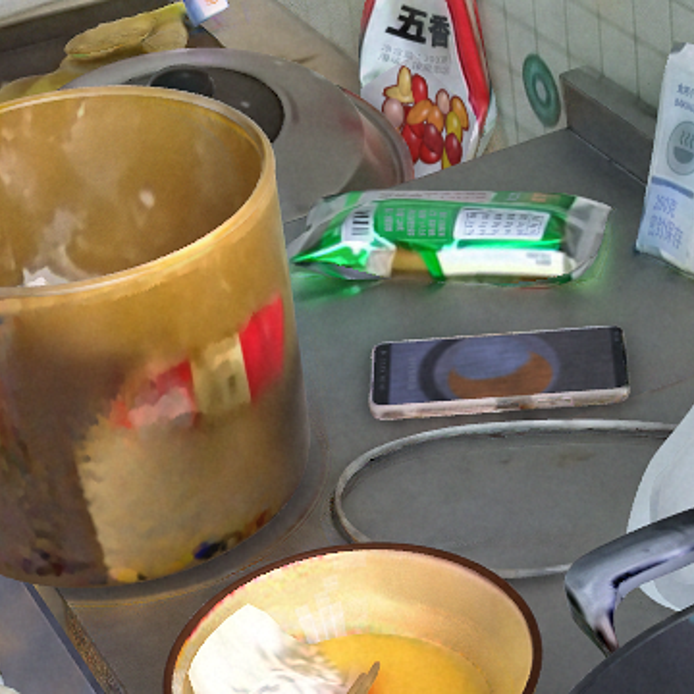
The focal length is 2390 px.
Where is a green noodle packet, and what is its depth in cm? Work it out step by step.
Pixel: (531, 220)
Edges: (295, 239), (600, 239)
Size in the image = 600 - 295 = 305 px
Real size ≈ 21.2 cm
Distance = focal length × real size / size in the image = 2390 × 21.2 / 305 = 166.1 cm
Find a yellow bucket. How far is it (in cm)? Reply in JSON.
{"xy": [168, 297], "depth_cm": 128.6}
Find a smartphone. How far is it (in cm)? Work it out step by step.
Pixel: (598, 351)
Edges: (370, 382), (628, 362)
Size in the image = √((628 - 370)² + (382 - 362)²) = 259 px
Real size ≈ 16.4 cm
Distance = focal length × real size / size in the image = 2390 × 16.4 / 259 = 151.3 cm
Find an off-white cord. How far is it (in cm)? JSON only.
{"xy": [590, 427], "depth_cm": 146.5}
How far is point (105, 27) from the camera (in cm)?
215.3
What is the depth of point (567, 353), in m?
1.524
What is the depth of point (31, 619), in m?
1.551
